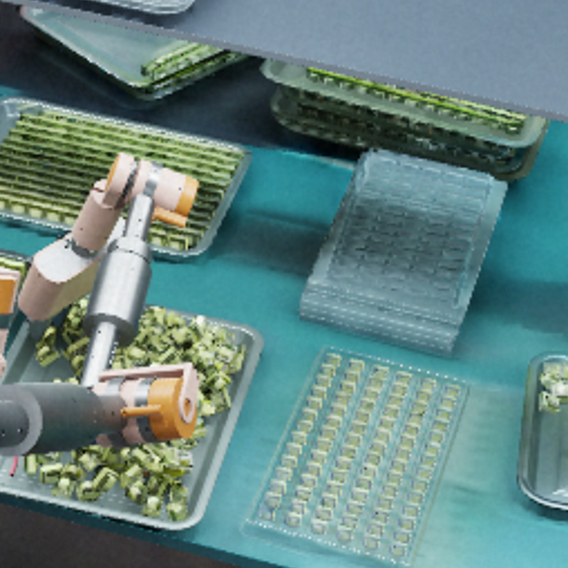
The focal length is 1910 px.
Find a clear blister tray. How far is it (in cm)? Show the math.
Pixel: (269, 533)
Opposite edges: (281, 434), (442, 486)
Size in pixels = √((442 − 281)² + (486 − 434)²) = 169 px
Real size ≈ 20.0 cm
Distance from the camera = focal length × real size / size in pixels = 1910 × 20.0 / 169 = 226.0 cm
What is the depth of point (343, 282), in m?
2.45
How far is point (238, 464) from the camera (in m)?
2.26
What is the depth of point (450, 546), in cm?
217.6
